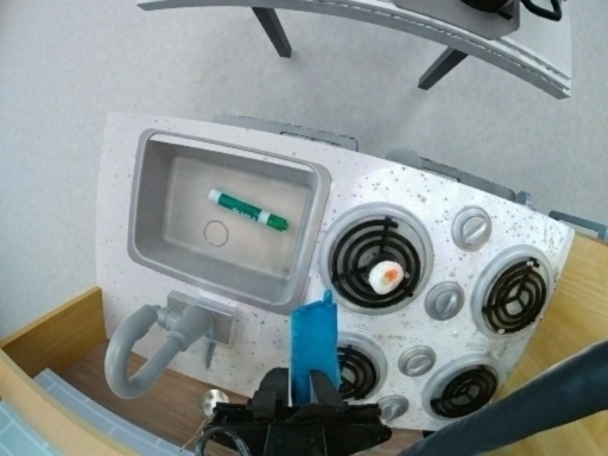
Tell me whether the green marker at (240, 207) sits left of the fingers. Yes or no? Yes.
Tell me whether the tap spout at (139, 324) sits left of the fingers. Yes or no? Yes.
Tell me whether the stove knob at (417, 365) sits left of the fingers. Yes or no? No.
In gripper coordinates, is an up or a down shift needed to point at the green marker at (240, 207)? up
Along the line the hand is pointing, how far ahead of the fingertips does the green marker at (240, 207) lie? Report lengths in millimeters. 189
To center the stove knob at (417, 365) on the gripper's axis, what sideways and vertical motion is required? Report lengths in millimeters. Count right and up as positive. 153, -60
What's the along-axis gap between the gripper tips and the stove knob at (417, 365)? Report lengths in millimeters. 148
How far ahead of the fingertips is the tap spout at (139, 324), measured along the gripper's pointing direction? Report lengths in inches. 0.6
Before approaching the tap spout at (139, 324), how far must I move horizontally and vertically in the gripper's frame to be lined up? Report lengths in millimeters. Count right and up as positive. -133, 33
